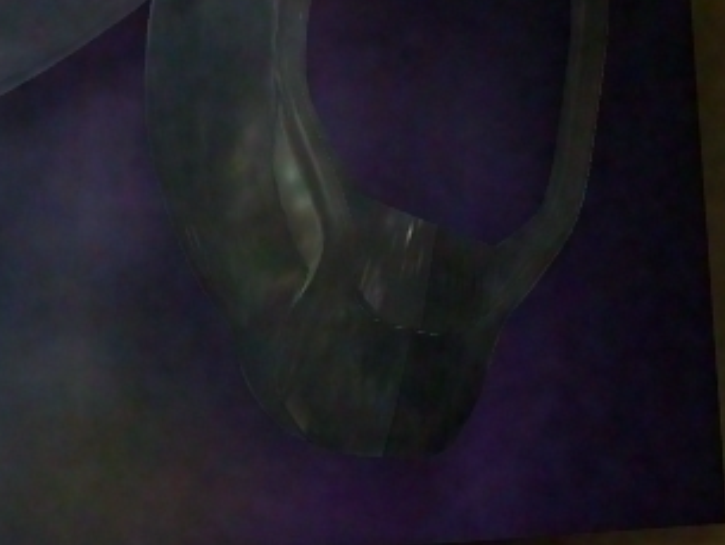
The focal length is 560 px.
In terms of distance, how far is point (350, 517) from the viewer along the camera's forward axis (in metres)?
0.092

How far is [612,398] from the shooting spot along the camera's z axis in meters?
0.110

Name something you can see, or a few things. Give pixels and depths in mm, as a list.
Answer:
- dark housing (355, 336): 85 mm

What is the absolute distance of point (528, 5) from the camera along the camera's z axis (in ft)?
0.399

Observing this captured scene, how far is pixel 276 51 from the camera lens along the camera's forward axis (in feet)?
0.243

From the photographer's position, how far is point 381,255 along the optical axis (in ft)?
0.282

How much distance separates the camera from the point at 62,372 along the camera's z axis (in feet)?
0.279

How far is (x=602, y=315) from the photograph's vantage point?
0.113 m
